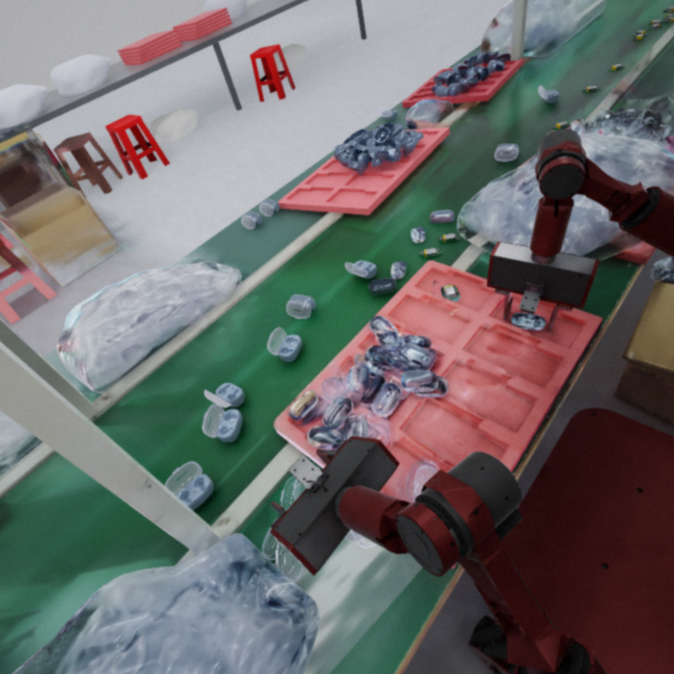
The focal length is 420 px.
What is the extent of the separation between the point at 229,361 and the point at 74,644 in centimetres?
55.4

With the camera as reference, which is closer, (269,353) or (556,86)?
(269,353)

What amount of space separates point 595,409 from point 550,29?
1.577 meters

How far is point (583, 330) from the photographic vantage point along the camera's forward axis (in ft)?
2.581

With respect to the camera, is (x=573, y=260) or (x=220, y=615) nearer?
(x=220, y=615)

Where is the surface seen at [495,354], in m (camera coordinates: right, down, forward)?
(0.294, 0.033, 0.799)

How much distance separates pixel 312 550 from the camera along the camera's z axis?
46.6cm

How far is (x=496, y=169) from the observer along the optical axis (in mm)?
1263

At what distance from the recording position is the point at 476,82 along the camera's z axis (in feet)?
5.344

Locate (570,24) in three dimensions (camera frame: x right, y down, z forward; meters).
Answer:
(0.991, -1.332, 1.812)

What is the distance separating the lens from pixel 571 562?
0.893 m

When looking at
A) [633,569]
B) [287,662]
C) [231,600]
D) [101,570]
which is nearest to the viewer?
[287,662]

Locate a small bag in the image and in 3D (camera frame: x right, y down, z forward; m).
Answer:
(419, 112), at (0.303, -0.825, 1.554)

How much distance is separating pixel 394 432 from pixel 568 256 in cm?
40.7

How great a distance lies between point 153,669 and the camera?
0.477m

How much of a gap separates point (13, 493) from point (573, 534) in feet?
3.790

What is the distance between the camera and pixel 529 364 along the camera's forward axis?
77.2cm

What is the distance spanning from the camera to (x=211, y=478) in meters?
0.759
